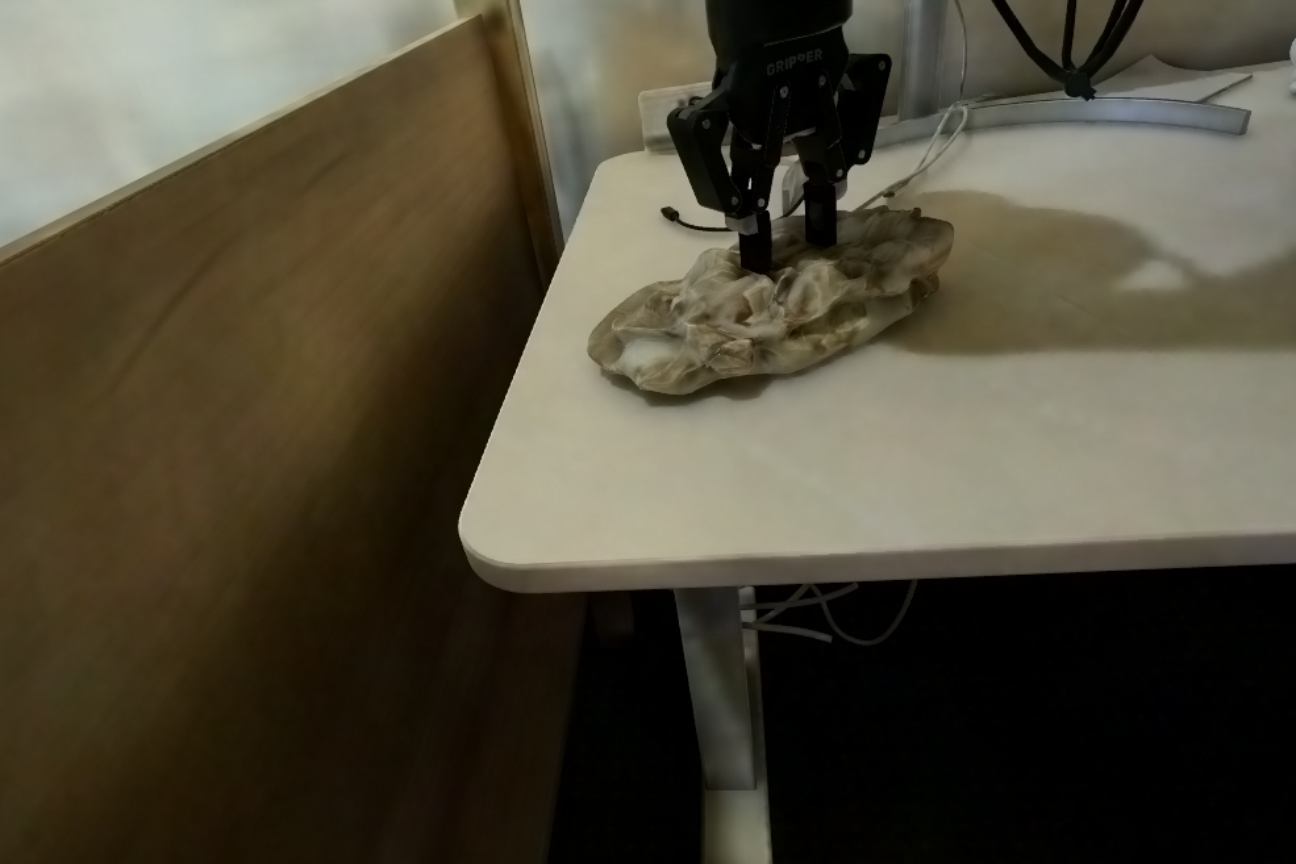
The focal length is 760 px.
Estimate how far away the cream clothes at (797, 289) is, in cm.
47.9
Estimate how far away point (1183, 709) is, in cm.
108.1
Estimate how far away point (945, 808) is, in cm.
102.2
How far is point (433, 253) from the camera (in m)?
0.611
